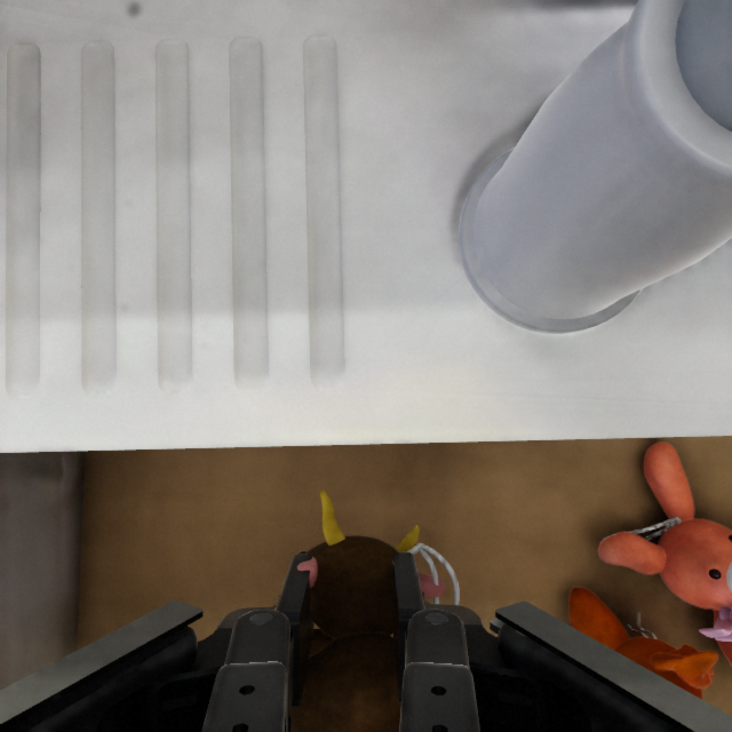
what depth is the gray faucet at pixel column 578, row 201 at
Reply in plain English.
The depth at the gray faucet at pixel column 578, row 201 is 85mm.
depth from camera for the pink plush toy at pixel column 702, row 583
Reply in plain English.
Looking through the camera, the pink plush toy at pixel column 702, row 583 is about 198mm away.
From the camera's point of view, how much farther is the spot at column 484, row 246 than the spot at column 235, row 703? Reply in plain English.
Along the depth axis, the spot at column 484, row 246 lies beyond the spot at column 235, row 703 by 40mm.
